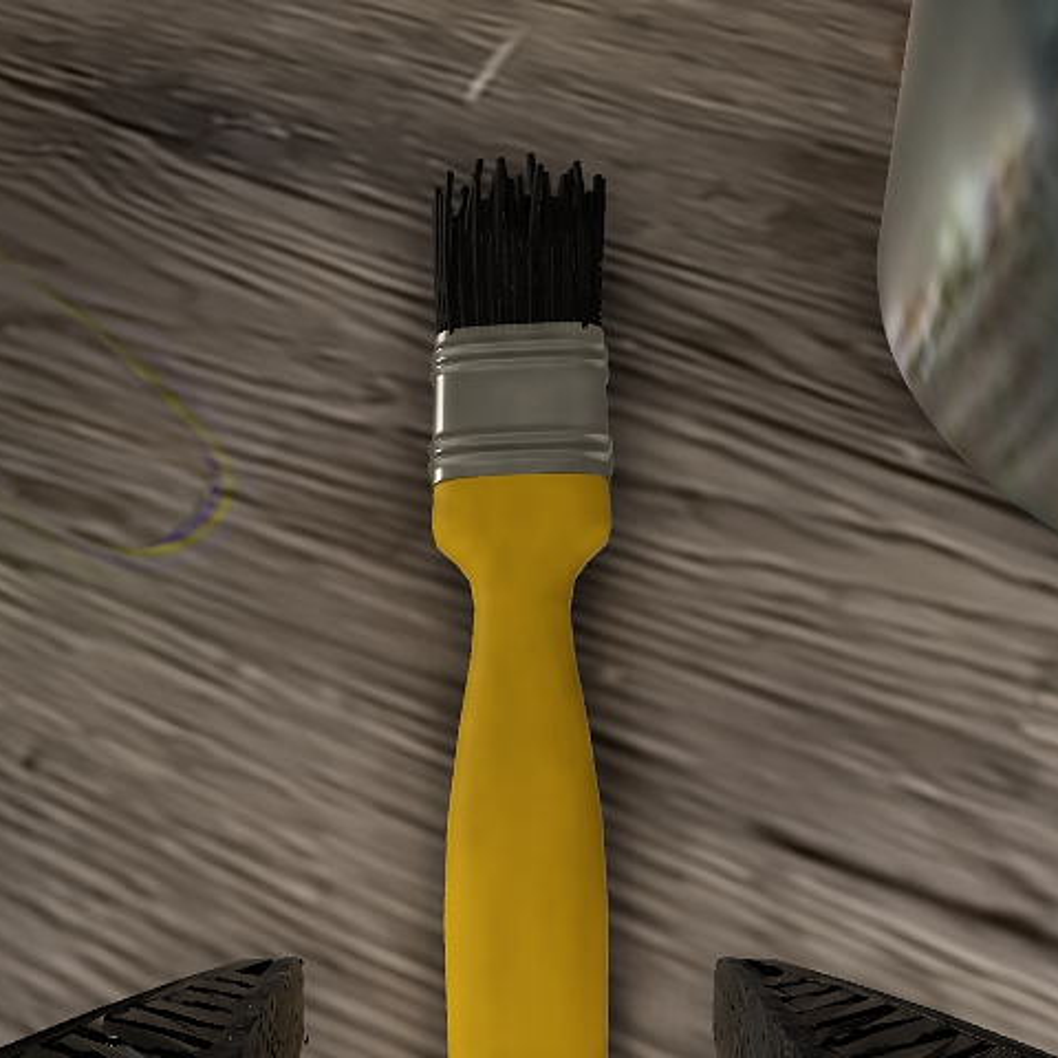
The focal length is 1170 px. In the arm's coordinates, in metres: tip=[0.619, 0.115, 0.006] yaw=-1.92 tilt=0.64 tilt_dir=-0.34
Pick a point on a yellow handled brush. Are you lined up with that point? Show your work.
Yellow handled brush: at (530, 292)
Where the gripper would land, going straight down: (506, 1003)
Offset right in the picture ~ 0.006 m
Offset up in the picture ~ 0.101 m
Picture right, in the arm's axes = (cos(yaw), sin(yaw)) = (cos(-1.92), sin(-1.92)) = (-0.342, -0.940)
Picture up, in the arm's axes = (-sin(yaw), cos(yaw)) = (0.940, -0.342)
Move = offset right * picture right + offset up * picture up = 0.006 * (-0.342, -0.940) + 0.101 * (0.940, -0.342) = (0.093, -0.040) m
New position = tip + move = (0.619, 0.115) + (0.093, -0.040) = (0.712, 0.075) m
Distance to move = sqrt(0.093**2 + (-0.040)**2) = 0.101 m
Lined up (within 0.02 m)? 0.101 >= 0.02, so no
